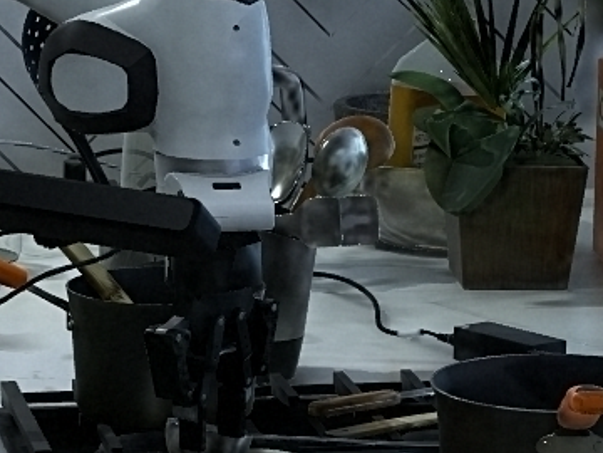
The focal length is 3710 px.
Along the camera's viewing axis, the green plant at (491, 195) is 3.84 meters out.
Between the surface at (496, 269) and the surface at (74, 41), the lens is nearest to the surface at (74, 41).
Measured from the camera, the surface at (277, 9) is 4.42 meters away.
The scene depth at the surface at (409, 93) is 4.04 meters.
The picture puts the surface at (573, 240) at a depth of 3.87 meters.
A string stretched from the green plant at (491, 195) to the surface at (277, 9) would measure 0.66 meters.
